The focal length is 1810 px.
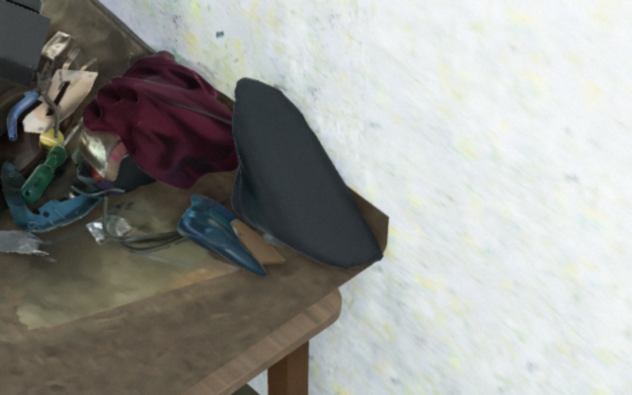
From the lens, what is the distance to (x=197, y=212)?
2.406 meters

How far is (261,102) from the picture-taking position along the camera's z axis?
7.827 ft

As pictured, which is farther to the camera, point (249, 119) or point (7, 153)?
point (7, 153)

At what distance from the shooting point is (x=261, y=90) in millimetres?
2395

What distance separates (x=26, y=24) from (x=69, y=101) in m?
0.460

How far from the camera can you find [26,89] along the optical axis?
263.5 centimetres

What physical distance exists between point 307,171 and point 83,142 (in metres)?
0.319

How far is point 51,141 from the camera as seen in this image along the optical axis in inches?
99.78

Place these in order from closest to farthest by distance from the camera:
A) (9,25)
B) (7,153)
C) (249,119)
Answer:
(9,25) < (249,119) < (7,153)

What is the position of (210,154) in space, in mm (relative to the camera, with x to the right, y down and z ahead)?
(-143, -58, 2449)

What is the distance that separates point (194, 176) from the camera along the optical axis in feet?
8.000

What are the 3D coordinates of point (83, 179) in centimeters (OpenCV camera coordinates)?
(-31.9, -2.5, 247.9)

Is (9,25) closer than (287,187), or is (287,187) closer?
(9,25)

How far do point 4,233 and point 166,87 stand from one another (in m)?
0.296

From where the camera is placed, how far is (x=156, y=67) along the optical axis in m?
2.525

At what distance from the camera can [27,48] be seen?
2146mm

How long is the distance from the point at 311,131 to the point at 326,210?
10.7 centimetres

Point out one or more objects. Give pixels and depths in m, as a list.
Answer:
- dark grey panel (272, 134): 2.381 m
- thin cable (159, 234): 2.420 m
- small brown cardboard (252, 242): 2.398 m
- cream slotted sheet (68, 105): 2.588 m
- maroon cloth (189, 133): 2.447 m
